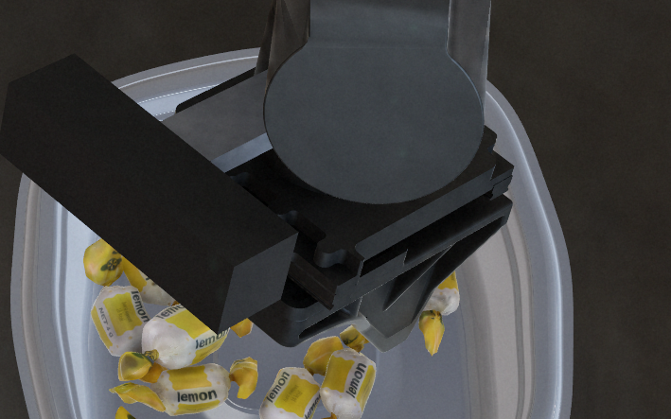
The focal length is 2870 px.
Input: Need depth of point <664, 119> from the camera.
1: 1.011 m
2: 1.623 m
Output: 1: 1.011 m
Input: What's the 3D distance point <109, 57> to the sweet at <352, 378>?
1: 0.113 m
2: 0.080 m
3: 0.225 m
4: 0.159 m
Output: 4: 0.159 m
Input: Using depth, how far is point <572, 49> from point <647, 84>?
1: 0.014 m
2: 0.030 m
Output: 2: 0.030 m
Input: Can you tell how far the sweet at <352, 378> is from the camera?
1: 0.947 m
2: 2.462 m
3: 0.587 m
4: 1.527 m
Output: 1: 0.947 m
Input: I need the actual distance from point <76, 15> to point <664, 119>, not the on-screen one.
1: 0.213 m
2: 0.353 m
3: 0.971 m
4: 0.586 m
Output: 1: 0.213 m
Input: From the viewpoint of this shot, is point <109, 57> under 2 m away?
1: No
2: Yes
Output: 2: Yes
